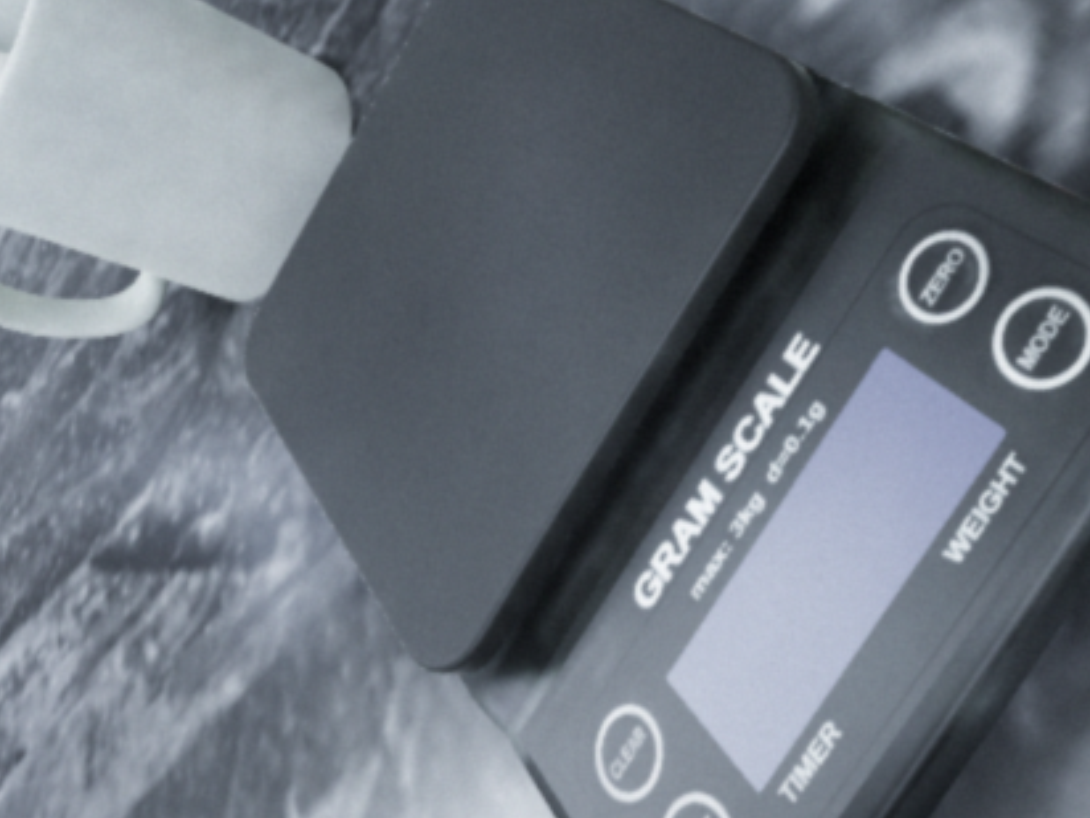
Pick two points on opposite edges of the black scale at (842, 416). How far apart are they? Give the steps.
Real span ≈ 12.8 cm
Edge pixels: (516, 751), (877, 100)
Span in the image = √((877 - 516)² + (751 - 100)²) = 744 px
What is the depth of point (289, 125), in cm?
33.6
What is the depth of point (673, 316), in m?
0.20
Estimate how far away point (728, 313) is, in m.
0.20
